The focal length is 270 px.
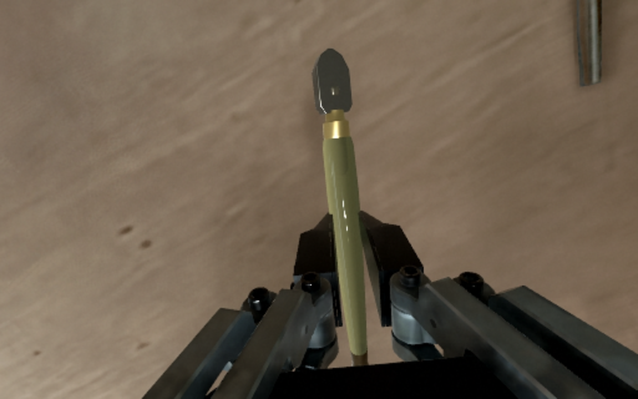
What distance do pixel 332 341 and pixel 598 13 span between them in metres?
0.215

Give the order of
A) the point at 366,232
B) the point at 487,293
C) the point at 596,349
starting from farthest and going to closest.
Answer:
the point at 366,232
the point at 487,293
the point at 596,349

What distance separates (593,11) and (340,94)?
0.497 feet

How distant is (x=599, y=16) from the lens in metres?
0.149

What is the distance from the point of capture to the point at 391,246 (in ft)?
0.287

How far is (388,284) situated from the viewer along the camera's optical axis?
0.078 m

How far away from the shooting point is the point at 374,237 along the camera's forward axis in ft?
0.309

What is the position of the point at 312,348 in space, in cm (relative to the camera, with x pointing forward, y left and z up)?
(7.3, 0.2, -4.0)

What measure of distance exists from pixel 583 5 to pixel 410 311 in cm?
19.9

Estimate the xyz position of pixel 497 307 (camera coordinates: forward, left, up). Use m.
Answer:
(0.053, -0.035, -0.021)

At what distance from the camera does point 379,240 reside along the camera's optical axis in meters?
0.092

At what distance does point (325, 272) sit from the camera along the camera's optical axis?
7.8 centimetres

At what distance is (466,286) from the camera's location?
62 mm

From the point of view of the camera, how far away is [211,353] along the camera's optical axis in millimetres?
47

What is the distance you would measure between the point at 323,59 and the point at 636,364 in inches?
4.75

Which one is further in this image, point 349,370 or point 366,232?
point 366,232

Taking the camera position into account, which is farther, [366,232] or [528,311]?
[366,232]
